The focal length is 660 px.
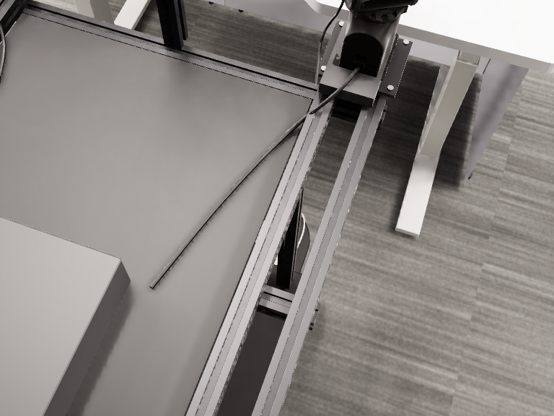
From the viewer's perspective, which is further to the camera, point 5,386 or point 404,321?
point 404,321

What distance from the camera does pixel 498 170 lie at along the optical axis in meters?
1.833

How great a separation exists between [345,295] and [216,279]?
0.825 metres

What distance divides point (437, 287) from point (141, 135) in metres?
0.966

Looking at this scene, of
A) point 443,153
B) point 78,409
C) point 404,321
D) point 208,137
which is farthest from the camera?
point 443,153

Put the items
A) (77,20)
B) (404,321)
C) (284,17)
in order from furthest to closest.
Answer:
(284,17), (404,321), (77,20)

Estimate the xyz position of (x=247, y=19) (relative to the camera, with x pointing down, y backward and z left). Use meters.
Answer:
(-0.586, -2.064, 0.091)

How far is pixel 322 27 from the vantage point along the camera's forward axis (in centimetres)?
201.8

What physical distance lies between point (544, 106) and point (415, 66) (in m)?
0.390

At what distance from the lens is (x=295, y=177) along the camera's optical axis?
0.931 meters

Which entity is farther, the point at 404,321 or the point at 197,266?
the point at 404,321

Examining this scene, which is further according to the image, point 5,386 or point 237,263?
point 237,263

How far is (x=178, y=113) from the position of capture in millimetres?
1000

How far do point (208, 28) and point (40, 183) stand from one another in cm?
122.6

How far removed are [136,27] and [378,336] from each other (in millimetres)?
1177

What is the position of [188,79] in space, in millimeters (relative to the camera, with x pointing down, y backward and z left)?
(-199, -1029, 137)

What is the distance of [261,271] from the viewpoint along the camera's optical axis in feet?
2.819

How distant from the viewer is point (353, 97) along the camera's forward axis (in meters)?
0.970

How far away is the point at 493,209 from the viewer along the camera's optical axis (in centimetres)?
177.6

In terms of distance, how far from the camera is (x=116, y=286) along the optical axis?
82.5 centimetres

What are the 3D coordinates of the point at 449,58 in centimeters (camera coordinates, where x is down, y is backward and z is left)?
(-43.9, -195.9, -50.9)

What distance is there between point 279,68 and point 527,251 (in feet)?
2.855

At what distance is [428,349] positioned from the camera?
1596 millimetres
